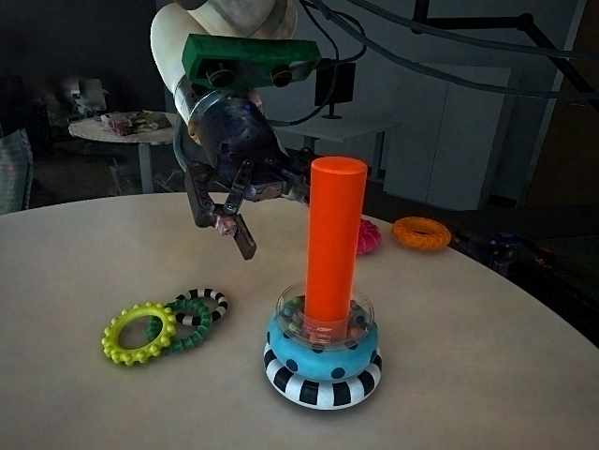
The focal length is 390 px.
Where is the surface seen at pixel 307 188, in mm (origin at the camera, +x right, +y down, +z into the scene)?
(8, -37, 395)

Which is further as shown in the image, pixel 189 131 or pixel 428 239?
pixel 428 239

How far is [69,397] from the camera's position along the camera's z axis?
31.7 centimetres

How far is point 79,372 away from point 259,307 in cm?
18.1

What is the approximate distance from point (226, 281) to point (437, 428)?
0.280 metres

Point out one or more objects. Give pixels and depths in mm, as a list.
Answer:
- dark green ring (204, 326): 380 mm
- orange upright post (323, 264): 293 mm
- yellow green ring (168, 333): 364 mm
- clear transparent ring (362, 310): 317 mm
- orange ring (402, 233): 584 mm

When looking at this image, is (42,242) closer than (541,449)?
No

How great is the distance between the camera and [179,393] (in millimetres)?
325

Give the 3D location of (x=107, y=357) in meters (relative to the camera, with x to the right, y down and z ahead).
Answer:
(-0.177, 0.122, 0.358)

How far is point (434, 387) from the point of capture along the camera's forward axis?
343 mm

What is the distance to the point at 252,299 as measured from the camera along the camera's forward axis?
0.449 m

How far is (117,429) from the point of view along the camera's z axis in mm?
293

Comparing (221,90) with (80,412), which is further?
(221,90)

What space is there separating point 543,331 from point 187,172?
0.406 m

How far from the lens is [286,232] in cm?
61.4

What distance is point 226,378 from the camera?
0.342 m

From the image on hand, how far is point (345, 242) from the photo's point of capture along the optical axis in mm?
284

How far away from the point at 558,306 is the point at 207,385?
0.493 meters
